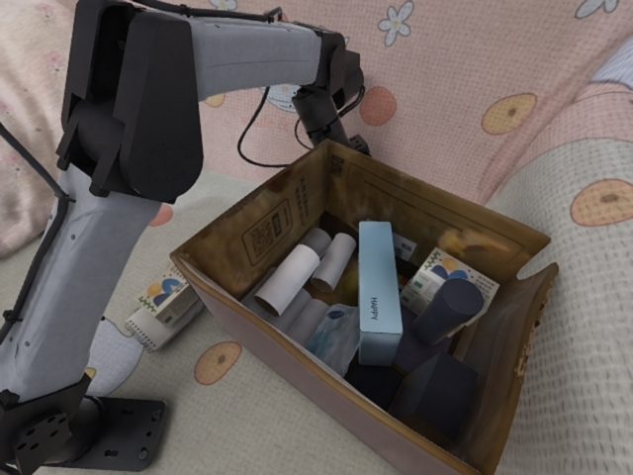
[request] What's the distance to the dark blue cylinder at x=464, y=294 from the camera position in inches? Just the number.
[reply] 12
[request] For the log: distance between the spot at x=463, y=114 and the spot at x=146, y=103 in inches? Just the number.
[reply] 19
[request] How far away does the spot at x=462, y=357 sit from the point where this was shot in inches? Just the number.
[reply] 14
